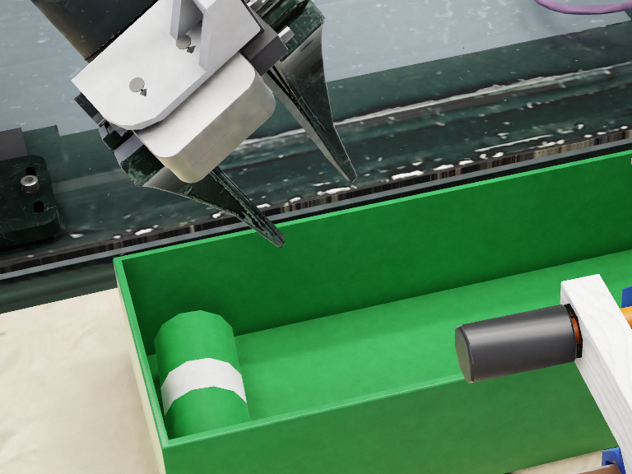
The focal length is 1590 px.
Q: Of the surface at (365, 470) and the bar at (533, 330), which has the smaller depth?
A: The bar at (533, 330).
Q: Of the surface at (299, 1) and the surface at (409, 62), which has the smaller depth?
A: The surface at (299, 1).
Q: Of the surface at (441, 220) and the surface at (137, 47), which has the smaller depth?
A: The surface at (137, 47).
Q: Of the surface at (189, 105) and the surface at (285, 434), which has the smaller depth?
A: The surface at (189, 105).
